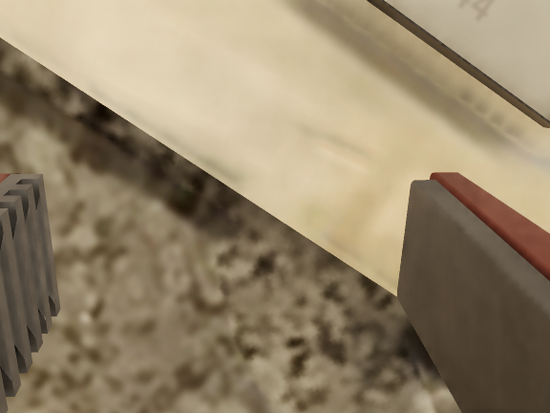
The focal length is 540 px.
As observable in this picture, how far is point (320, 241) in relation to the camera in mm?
124

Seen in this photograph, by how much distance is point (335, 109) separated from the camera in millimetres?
118

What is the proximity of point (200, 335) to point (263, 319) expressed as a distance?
0.018 m

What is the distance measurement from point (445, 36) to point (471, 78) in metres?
0.010

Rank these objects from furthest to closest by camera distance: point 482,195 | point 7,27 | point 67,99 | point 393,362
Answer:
point 393,362 > point 67,99 > point 7,27 > point 482,195

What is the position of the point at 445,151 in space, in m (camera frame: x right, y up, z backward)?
(0.037, 0.012, -0.121)

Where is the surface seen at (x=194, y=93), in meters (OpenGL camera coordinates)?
(-0.017, 0.024, -0.115)

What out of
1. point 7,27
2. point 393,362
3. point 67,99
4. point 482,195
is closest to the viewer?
point 482,195

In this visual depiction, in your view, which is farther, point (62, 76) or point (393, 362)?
point (393, 362)

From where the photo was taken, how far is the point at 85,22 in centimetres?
11.1

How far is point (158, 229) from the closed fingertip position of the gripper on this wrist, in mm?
70

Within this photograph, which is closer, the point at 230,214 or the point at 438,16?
the point at 438,16

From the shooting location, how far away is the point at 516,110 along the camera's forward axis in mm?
120

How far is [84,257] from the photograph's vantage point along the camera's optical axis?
5.56 inches

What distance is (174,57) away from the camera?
0.372 feet

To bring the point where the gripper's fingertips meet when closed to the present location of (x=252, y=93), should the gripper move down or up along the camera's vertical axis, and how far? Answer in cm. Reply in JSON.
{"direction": "up", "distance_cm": 2.9}

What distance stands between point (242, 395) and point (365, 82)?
3.59 inches

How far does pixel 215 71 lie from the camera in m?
0.115

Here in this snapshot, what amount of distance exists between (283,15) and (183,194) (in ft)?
0.168

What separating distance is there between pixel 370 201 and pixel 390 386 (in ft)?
0.200

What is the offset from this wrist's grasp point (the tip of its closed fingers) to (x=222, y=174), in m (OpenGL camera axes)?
(-0.005, 0.012, -0.045)

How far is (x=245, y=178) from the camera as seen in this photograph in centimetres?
12.0

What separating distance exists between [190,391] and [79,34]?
0.321 ft

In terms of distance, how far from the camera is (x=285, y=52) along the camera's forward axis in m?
0.114

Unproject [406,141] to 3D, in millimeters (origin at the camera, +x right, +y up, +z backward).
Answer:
(28, 14, -120)

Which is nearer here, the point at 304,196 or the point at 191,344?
the point at 304,196

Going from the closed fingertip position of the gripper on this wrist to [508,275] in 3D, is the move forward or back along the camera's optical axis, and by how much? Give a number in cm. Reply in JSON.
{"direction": "back", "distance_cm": 2.6}
